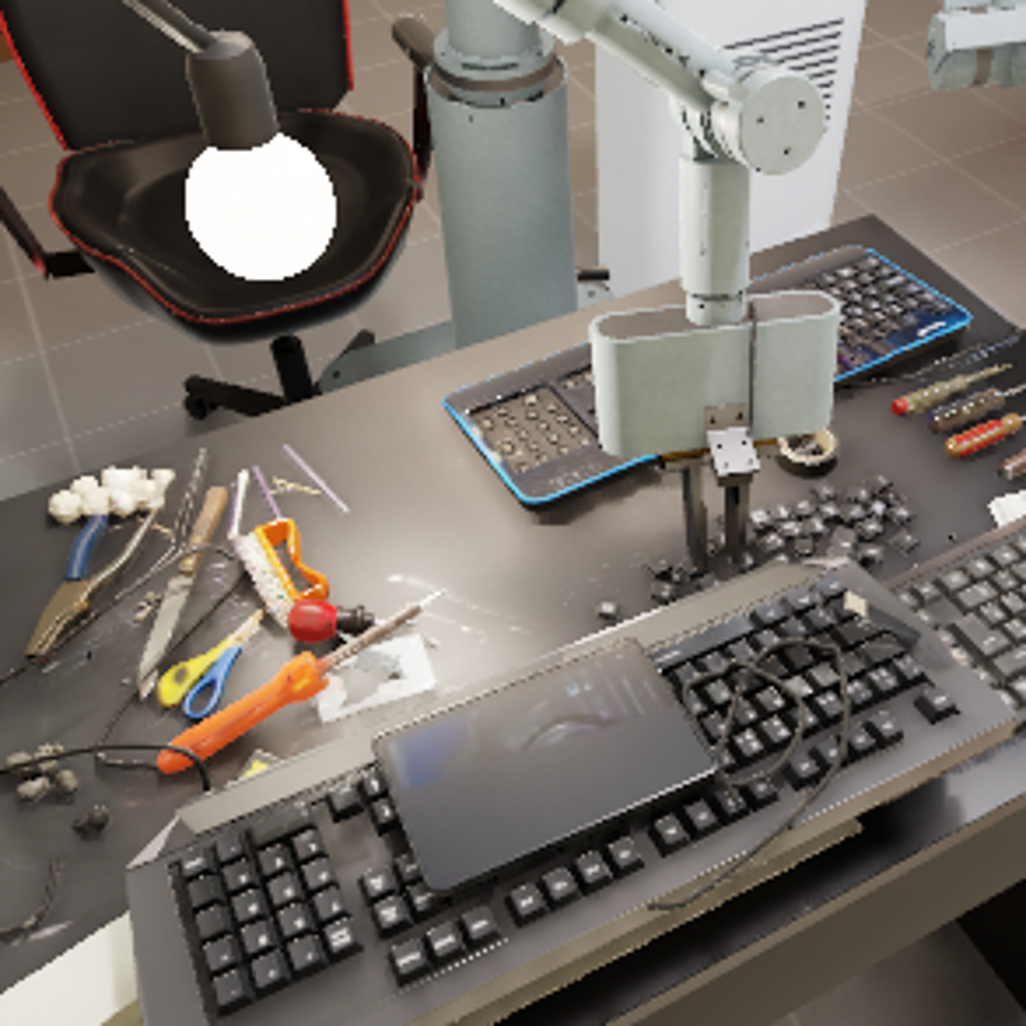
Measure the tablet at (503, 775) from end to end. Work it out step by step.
Physical size: about 16.8 cm
Edges: (399, 820), (679, 700)
Size in the image = sqrt((679 - 399)^2 + (820 - 700)^2) = 305 px
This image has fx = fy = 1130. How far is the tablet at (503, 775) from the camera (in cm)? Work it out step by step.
Distance = focal length * physical size / size in the image = 1130 * 16.8 / 305 = 62.2 cm
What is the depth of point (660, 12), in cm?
56.7
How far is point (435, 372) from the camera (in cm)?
100.7
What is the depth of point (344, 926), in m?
0.568
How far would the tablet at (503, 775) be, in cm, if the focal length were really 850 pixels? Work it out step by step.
Distance = focal length * physical size / size in the image = 850 * 16.8 / 305 = 46.8 cm
